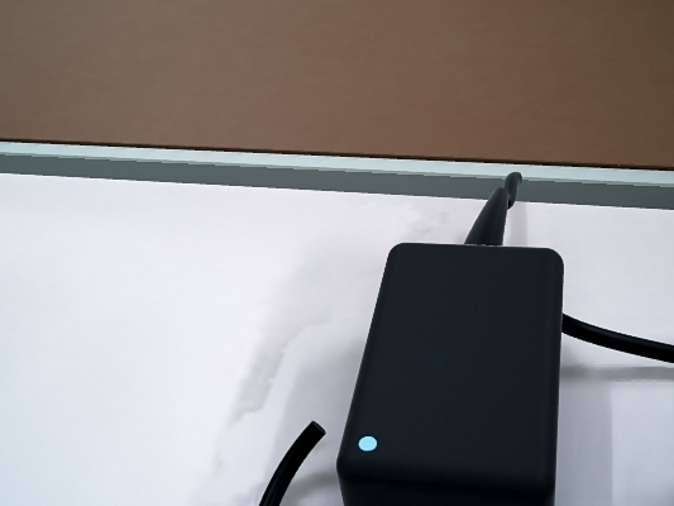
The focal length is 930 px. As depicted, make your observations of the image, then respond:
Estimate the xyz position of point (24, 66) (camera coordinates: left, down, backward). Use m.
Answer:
(0.132, -0.079, -0.390)

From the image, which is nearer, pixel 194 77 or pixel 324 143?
pixel 324 143

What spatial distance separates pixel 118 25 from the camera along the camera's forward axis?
1.340ft

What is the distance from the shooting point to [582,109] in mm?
312

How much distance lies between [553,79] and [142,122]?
0.150 m

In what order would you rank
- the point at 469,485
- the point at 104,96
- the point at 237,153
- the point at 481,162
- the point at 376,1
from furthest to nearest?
the point at 376,1 → the point at 104,96 → the point at 237,153 → the point at 481,162 → the point at 469,485

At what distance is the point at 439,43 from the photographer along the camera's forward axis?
35.9 centimetres

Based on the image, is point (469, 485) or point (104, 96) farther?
point (104, 96)

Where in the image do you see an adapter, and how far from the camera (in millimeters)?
(433, 339), 202 millimeters

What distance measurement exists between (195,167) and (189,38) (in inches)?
3.64

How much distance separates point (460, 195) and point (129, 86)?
146 millimetres

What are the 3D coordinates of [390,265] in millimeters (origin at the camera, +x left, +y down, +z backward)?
(-13, 3, -223)

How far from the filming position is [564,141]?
299 mm

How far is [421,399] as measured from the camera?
0.189 metres

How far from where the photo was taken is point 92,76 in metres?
0.375

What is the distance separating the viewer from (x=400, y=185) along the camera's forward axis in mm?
304

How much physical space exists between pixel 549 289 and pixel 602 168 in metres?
0.093

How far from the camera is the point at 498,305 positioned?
0.679 feet
